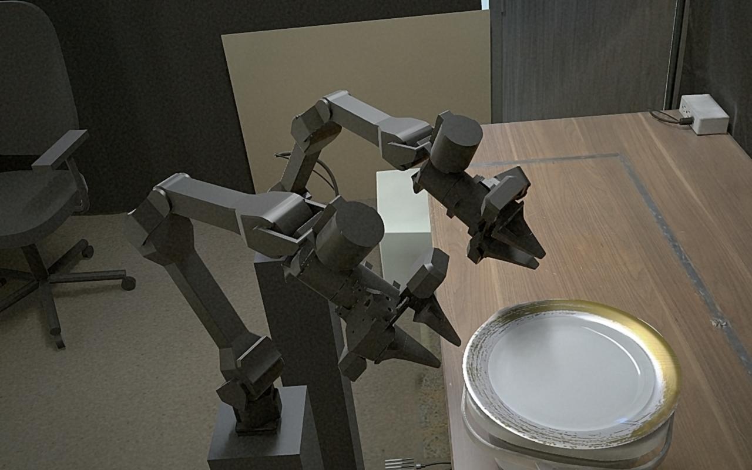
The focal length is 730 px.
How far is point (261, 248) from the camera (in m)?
0.83
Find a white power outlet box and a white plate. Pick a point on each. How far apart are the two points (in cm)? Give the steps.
White power outlet box: pixel (702, 107), depth ≈ 178.5 cm
White plate: pixel (610, 383), depth ≈ 87.8 cm
Gap across the image ≈ 71.6 cm
Depth gap = 178.5 − 87.8 = 90.7 cm
Straight-line distance = √(gap across the image² + depth gap²) = √(71.6² + 90.7²) = 115.6 cm
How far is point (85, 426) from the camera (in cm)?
235.2
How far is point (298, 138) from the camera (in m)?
1.24
